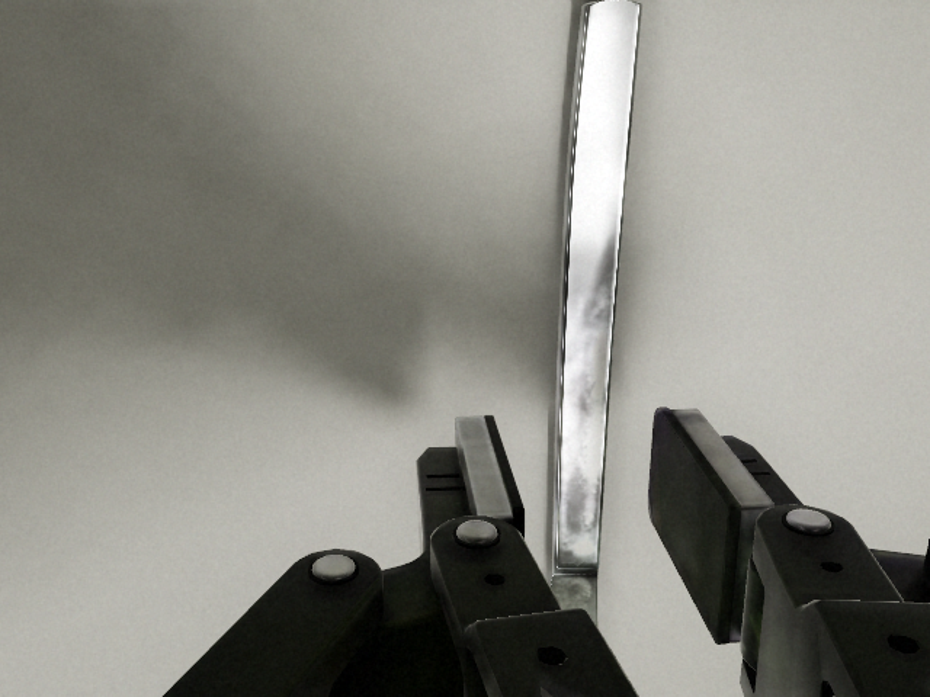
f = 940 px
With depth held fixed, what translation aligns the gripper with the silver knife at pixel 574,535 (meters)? Approximately 0.008m right and 0.029m down.
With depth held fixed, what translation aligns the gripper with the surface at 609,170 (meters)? Approximately 0.009m right and 0.048m up.
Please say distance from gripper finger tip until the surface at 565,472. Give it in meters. My estimate: 0.030m.
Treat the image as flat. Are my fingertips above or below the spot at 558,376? The fingertips appear below the spot at 558,376 in the image.
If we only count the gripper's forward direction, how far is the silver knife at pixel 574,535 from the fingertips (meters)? 0.026m ahead.
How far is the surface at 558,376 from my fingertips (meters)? I estimate 0.027m.
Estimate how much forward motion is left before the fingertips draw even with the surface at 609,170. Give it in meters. Something like 0.026m.
